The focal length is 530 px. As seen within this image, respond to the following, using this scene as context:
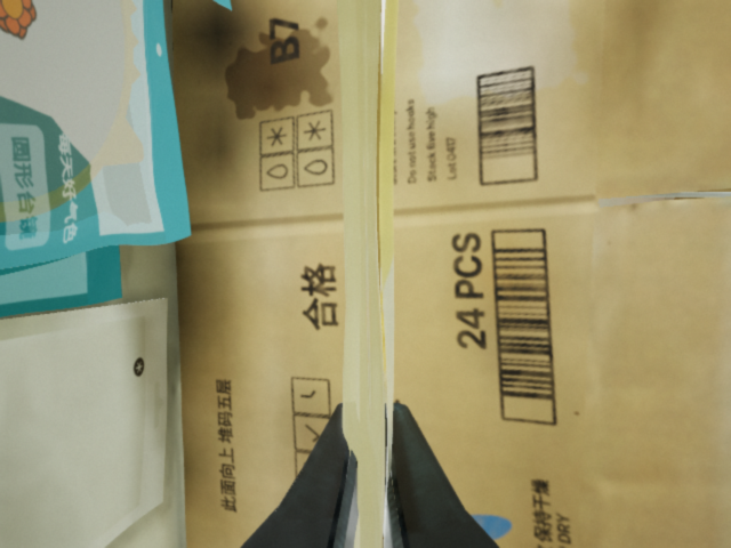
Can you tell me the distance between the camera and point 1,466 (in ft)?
0.66

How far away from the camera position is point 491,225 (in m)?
0.26

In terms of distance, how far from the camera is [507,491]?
26.4 cm

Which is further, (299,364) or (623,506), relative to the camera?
(299,364)

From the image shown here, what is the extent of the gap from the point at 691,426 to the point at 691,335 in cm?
4.1

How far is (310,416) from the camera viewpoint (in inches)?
11.70

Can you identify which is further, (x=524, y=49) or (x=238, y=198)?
(x=238, y=198)

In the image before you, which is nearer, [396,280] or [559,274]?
[559,274]

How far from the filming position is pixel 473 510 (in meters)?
0.27

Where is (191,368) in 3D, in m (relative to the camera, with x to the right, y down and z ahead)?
(-0.105, 0.057, 0.323)

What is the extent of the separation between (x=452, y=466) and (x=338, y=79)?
207 mm

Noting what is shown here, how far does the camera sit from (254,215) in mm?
298

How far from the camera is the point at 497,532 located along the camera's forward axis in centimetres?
26.7

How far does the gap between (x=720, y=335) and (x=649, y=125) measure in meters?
0.10

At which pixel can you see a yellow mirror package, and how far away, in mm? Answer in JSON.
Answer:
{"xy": [360, 183], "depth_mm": 76}

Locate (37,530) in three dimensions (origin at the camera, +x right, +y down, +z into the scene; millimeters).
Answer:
(-134, 105, 218)

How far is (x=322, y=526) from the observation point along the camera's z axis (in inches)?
2.42

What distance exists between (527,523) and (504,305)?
0.355 ft
